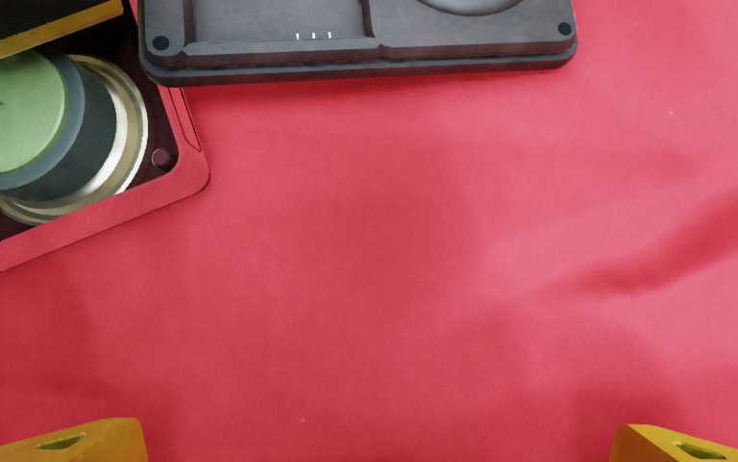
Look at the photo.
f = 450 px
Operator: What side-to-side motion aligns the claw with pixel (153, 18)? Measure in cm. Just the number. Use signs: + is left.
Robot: 5.1
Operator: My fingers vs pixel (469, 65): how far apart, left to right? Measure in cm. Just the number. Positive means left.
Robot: -2.4
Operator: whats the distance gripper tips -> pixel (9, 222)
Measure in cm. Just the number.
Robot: 11.3
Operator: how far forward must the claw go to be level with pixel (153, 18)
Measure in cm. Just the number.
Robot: 4.4
